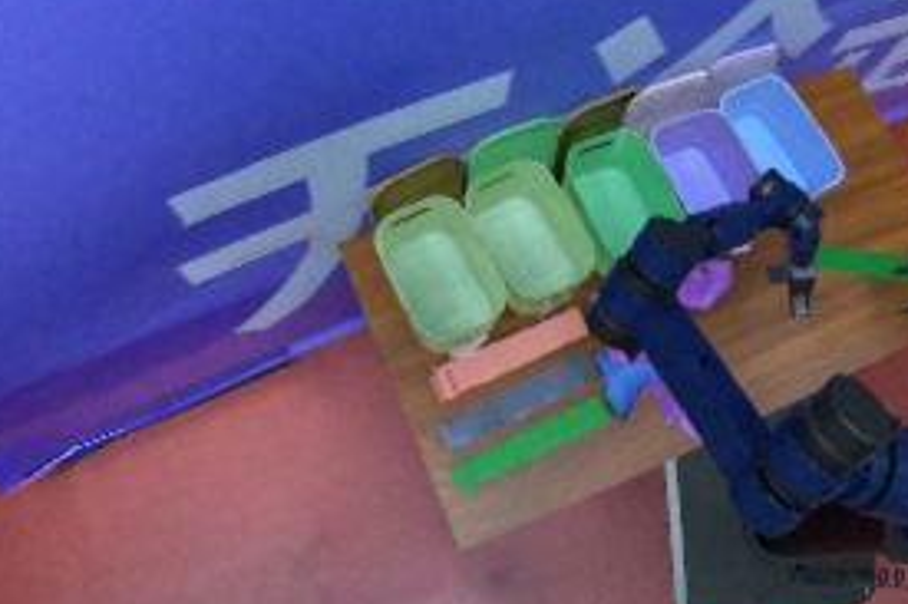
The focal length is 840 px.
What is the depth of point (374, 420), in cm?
220.7
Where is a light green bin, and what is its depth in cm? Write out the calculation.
Location: (536, 245)
Opposite edges: (497, 168), (562, 300)
Size in the image = √((562 - 497)² + (300 - 168)²) = 147 px
True size ≈ 25.6 cm
Depth = focal length · true size / size in the image = 840 · 25.6 / 147 = 146.3 cm
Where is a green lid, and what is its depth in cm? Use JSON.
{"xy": [487, 153], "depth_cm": 136.7}
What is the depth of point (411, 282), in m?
1.52
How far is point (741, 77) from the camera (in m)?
1.43
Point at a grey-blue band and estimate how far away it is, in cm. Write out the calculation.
Location: (539, 394)
Opposite edges: (442, 438), (590, 364)
Size in the image = √((590 - 442)² + (438 - 364)²) = 165 px
True size ≈ 29.4 cm
Depth = focal length · true size / size in the image = 840 · 29.4 / 165 = 149.7 cm
